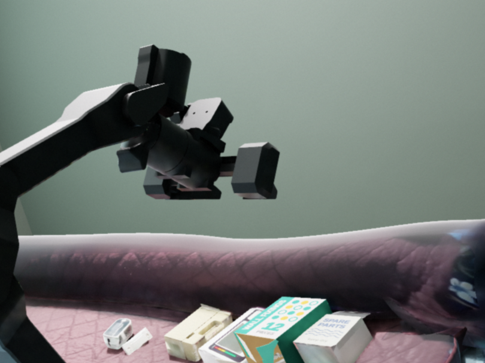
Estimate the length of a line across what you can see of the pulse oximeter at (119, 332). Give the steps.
Real size ≈ 5.9 cm
Edge pixels: (106, 345), (131, 321)
Size in the image = √((131 - 106)² + (345 - 321)²) = 35 px
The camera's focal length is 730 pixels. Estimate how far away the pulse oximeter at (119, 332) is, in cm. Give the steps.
Distance from the camera = focal length × real size / size in the image = 730 × 5.9 / 35 = 123.1 cm
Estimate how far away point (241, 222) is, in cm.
252.4
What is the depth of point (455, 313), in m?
0.95
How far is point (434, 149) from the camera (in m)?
1.99
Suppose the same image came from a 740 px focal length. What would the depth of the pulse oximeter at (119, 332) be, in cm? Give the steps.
Distance from the camera = focal length × real size / size in the image = 740 × 5.9 / 35 = 124.7 cm
